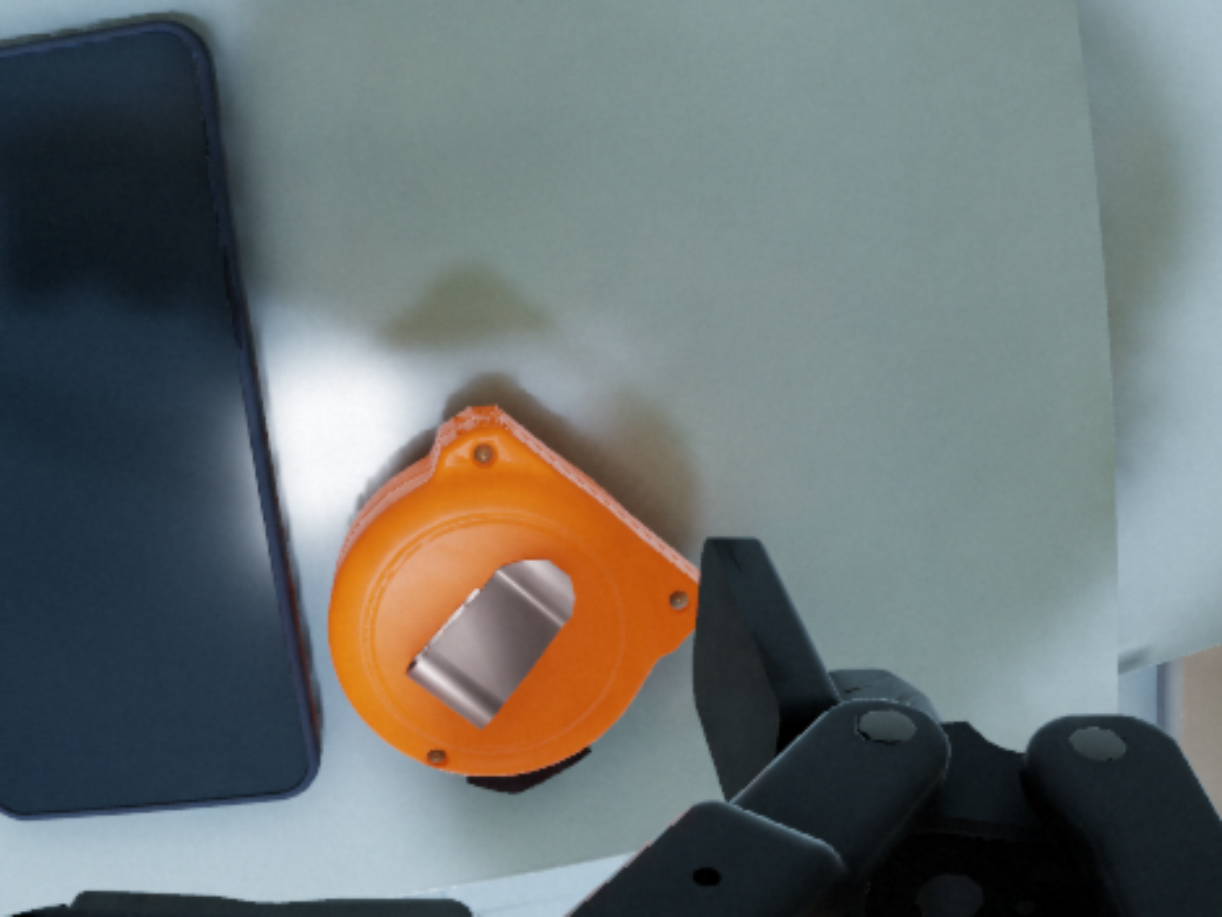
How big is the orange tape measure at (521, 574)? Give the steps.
True size ≈ 6.8 cm
Edges: (383, 739), (599, 484)
Apparent size = √((599 − 383)² + (739 − 484)²) = 334 px
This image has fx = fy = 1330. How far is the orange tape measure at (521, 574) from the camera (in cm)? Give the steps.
Depth = focal length × true size ÷ apparent size = 1330 × 6.8 ÷ 334 = 27.1 cm
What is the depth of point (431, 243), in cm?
27.6
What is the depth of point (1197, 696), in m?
1.140
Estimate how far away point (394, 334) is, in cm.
27.9
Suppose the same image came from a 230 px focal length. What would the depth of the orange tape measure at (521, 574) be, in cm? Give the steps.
Depth = focal length × true size ÷ apparent size = 230 × 6.8 ÷ 334 = 4.7 cm
